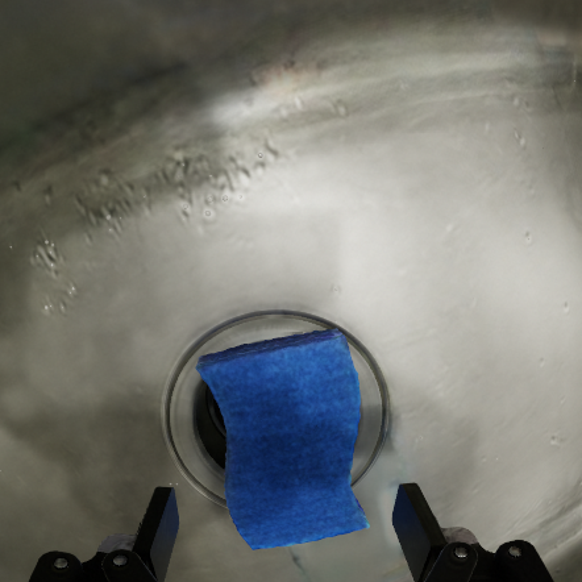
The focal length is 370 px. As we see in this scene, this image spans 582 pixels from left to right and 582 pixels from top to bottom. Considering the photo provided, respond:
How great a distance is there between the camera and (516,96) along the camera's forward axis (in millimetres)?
172

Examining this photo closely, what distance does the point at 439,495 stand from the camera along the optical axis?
0.190 metres

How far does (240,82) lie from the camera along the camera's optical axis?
153 millimetres

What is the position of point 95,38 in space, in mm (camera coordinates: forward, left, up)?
(109, 75, 100)

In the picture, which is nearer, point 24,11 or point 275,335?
point 24,11

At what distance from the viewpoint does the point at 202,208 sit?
168 millimetres

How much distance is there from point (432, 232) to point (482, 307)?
50 mm

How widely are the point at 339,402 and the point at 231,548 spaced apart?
119 millimetres

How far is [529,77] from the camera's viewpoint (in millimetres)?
170

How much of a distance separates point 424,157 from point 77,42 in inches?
6.54

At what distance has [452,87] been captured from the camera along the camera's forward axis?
16.8 cm

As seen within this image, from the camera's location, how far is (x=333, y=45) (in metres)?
0.150

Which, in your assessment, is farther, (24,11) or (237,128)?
(237,128)

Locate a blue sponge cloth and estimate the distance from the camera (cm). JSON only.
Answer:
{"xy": [304, 464], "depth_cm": 16.6}

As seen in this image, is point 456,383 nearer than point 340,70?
No

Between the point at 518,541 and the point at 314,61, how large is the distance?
0.208 m

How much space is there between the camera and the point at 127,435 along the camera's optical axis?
7.01 inches

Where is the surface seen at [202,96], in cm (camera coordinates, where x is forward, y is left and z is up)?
(15.3, 4.0, 9.0)
